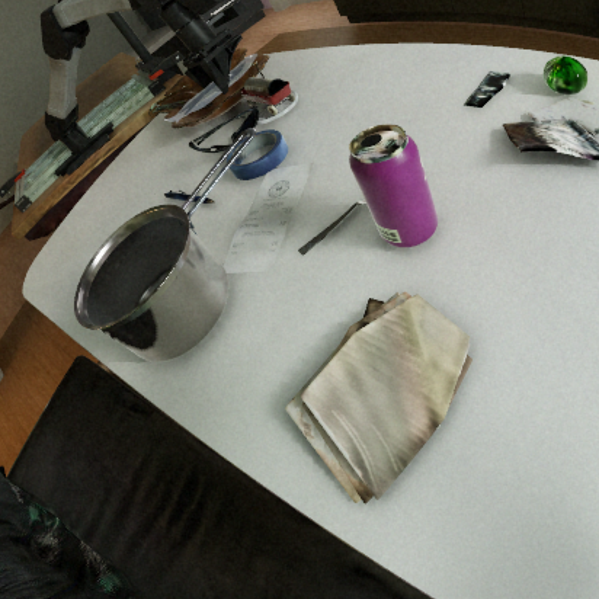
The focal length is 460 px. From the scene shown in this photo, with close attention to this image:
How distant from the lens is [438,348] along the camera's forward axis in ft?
1.237

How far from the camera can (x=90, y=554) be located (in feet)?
2.137

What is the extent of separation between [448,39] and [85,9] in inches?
83.42

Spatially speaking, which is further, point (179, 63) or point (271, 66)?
point (179, 63)

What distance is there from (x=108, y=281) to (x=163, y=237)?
90 mm

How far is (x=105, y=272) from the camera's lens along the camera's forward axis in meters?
0.560

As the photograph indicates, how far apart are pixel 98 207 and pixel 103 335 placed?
0.389m

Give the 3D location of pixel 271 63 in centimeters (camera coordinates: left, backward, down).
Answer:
(6.5, -95.3, -53.7)

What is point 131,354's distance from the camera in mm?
574

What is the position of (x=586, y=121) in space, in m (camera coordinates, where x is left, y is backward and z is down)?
(-0.352, -0.480, -0.245)

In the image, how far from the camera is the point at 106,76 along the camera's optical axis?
5.497ft

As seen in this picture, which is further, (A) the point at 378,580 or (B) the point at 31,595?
(B) the point at 31,595

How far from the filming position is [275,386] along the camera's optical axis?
447mm

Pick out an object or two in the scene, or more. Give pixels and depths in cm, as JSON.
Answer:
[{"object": "silver metal pot", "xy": [147, 258], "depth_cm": 59.5}, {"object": "black bolster", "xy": [15, 570], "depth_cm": 55.4}]

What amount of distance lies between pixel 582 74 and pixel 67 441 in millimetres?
1113

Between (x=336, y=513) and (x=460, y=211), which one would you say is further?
(x=460, y=211)

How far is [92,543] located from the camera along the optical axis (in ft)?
2.247

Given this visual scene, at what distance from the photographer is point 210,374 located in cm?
49.3
